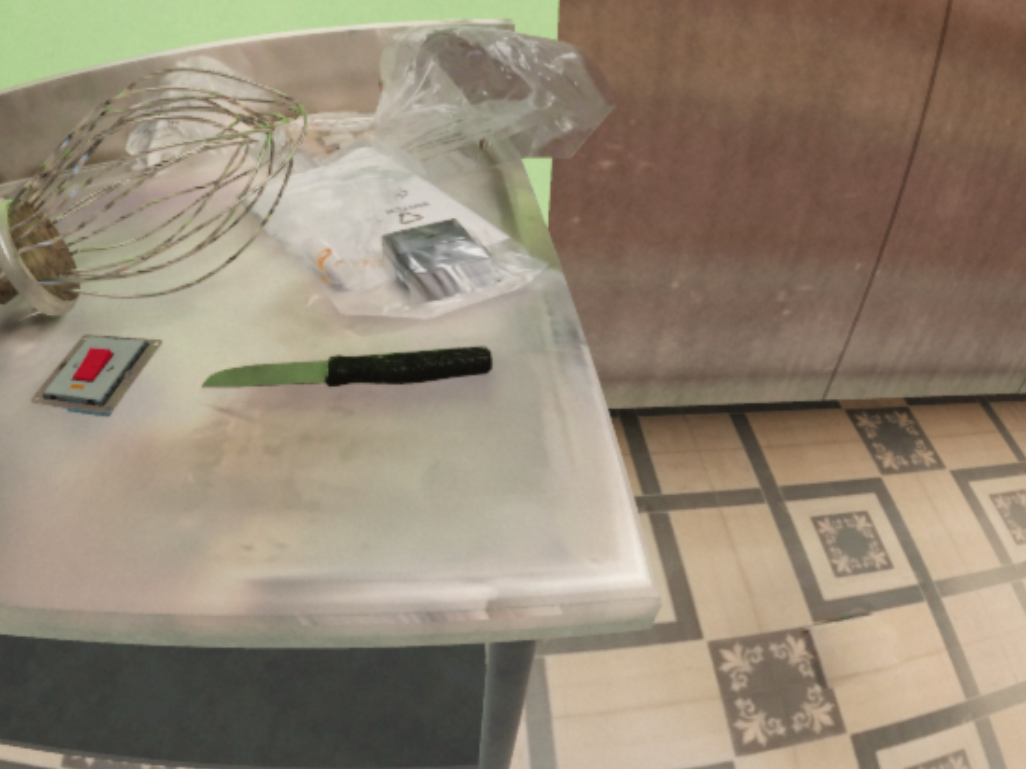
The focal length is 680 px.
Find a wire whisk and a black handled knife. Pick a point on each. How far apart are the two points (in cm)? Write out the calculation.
Wire whisk: at (45, 282), depth ≈ 50.7 cm
Black handled knife: at (463, 366), depth ≈ 47.9 cm
Gap across the image ≈ 36.1 cm
Depth gap = 50.7 − 47.9 = 2.8 cm
Distance = √(gap across the image² + depth gap²) = √(36.1² + 2.8²) = 36.2 cm
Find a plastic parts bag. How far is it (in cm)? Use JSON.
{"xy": [370, 224], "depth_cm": 63.4}
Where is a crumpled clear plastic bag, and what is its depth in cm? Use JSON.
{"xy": [549, 99], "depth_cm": 71.6}
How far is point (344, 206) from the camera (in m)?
0.649
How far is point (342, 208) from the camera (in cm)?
64.7
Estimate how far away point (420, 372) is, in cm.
47.5
